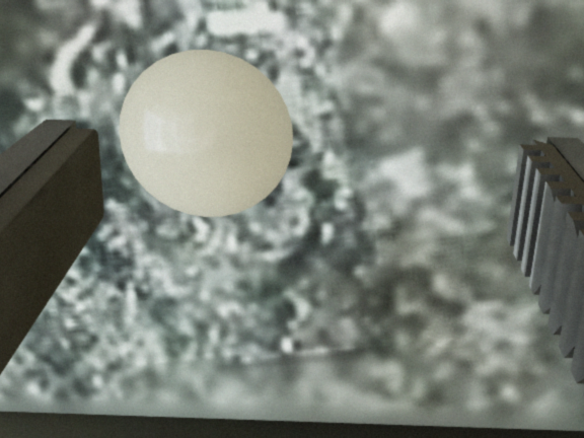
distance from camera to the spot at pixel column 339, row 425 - 160 mm
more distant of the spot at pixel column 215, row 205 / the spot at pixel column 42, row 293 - the spot at pixel column 215, row 205
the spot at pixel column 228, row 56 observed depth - 131 mm
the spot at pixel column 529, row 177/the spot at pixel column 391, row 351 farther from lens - the spot at pixel column 391, row 351
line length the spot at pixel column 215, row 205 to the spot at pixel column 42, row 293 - 62 mm
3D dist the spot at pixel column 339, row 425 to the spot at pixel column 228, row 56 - 76 mm
